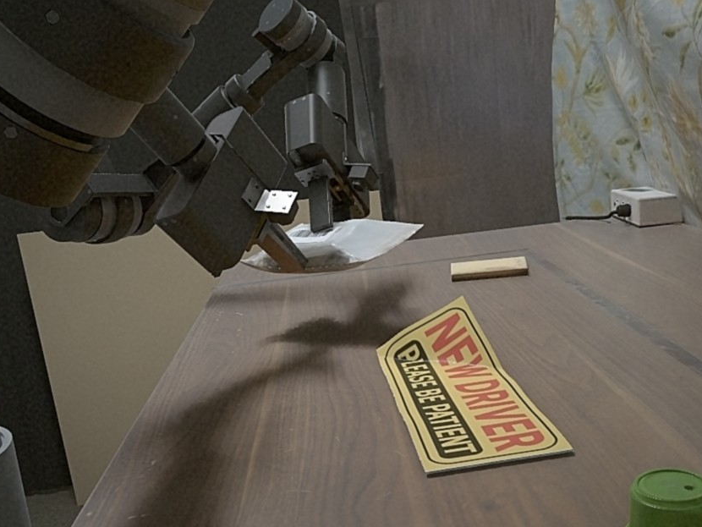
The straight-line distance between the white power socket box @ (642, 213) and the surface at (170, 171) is 2.4 feet.
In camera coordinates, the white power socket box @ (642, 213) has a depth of 4.3 feet.
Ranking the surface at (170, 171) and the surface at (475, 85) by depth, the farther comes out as the surface at (475, 85).
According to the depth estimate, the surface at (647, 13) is 3.8 feet from the camera.
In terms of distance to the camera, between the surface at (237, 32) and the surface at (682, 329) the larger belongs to the surface at (237, 32).
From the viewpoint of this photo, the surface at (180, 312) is 8.3 feet away.
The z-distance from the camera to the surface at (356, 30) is 7.9 feet.
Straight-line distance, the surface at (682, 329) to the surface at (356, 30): 6.0 feet.
